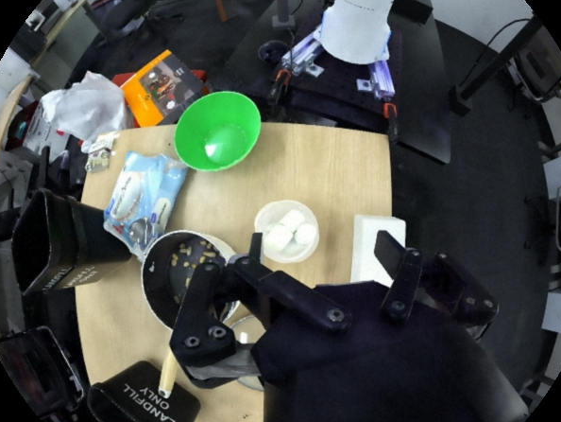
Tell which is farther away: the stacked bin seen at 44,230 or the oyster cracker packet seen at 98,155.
Comparing the oyster cracker packet seen at 98,155 and the stacked bin seen at 44,230, the more distant object is the oyster cracker packet.
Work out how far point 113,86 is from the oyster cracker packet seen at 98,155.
The 3D distance between point 113,86 and the oyster cracker packet seen at 98,155 comes to 409 millimetres.
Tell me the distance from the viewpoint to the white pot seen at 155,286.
From where the picture was taken, the white pot seen at 155,286 is about 327 millimetres away.
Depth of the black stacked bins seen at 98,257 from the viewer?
The black stacked bins seen at 98,257 lies at roughly 270 millimetres from the camera.
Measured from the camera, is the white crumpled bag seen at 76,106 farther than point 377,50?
Yes.
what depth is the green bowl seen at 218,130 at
The distance from the camera to the green bowl seen at 218,130 is 410 millimetres.
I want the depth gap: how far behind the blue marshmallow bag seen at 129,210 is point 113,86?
Seen from the camera, point 113,86 lies further off than the blue marshmallow bag seen at 129,210 by about 254 millimetres.
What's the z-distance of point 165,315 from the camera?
In camera coordinates, point 165,315 has a depth of 306 millimetres.
